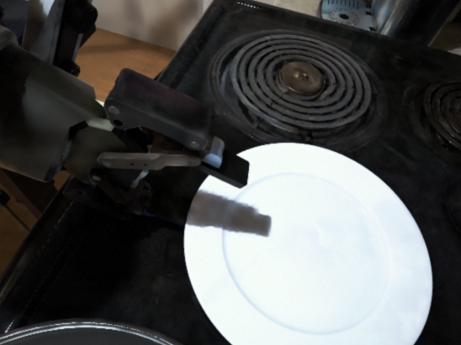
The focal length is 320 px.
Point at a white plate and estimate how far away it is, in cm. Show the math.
Pixel: (341, 267)
Edge pixels: (185, 256), (429, 256)
Size in the image = 429 - 185 = 244 px
Physical size ~ 22.1 cm
Distance from the camera = focal length * physical size / size in the image = 320 * 22.1 / 244 = 29.0 cm
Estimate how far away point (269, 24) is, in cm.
51.8
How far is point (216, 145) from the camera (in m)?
0.21
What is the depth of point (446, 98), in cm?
43.6
